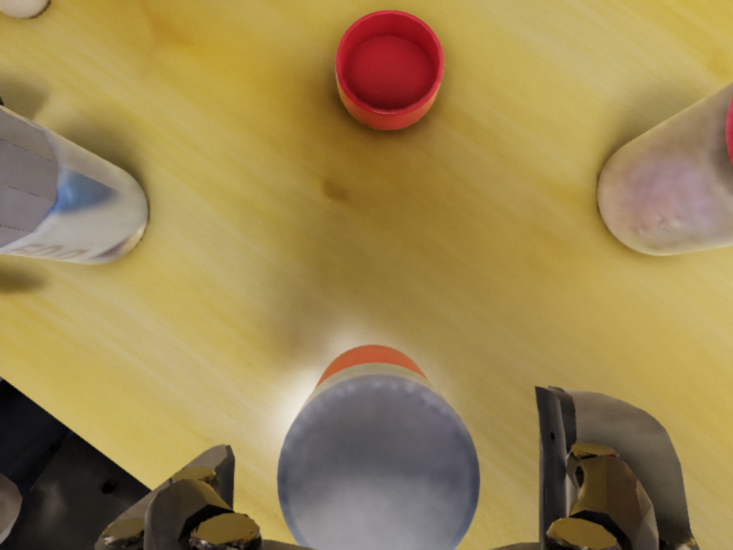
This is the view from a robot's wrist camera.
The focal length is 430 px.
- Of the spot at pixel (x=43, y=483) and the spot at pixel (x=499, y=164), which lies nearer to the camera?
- the spot at pixel (x=499, y=164)
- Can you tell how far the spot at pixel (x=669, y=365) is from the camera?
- around 0.219 m
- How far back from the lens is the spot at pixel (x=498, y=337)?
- around 0.220 m
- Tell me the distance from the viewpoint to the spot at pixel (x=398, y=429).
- around 0.122 m
